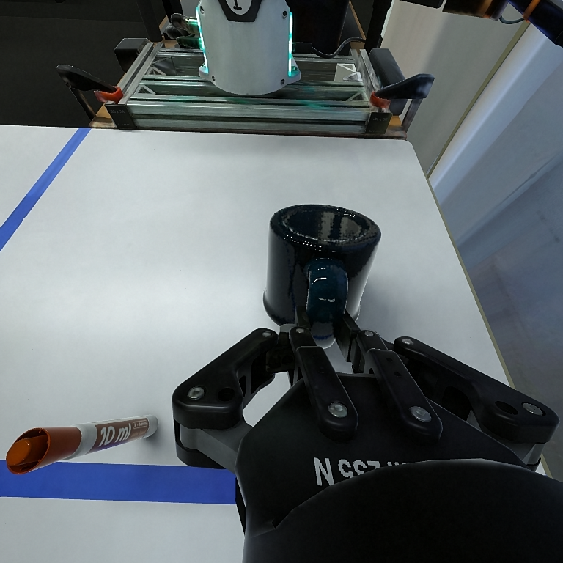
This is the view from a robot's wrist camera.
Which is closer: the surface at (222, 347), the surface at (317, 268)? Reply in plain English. I'd say the surface at (317, 268).
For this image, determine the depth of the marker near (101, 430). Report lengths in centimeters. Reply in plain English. Roughly 14.2 centimeters.
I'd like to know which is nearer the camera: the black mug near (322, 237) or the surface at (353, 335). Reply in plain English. The surface at (353, 335) is nearer the lens.
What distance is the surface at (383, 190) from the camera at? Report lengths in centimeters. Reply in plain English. About 36.3 centimeters.
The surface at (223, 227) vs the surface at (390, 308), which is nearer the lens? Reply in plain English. The surface at (390, 308) is nearer.
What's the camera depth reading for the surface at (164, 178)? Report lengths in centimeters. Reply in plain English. 36.5 centimeters.
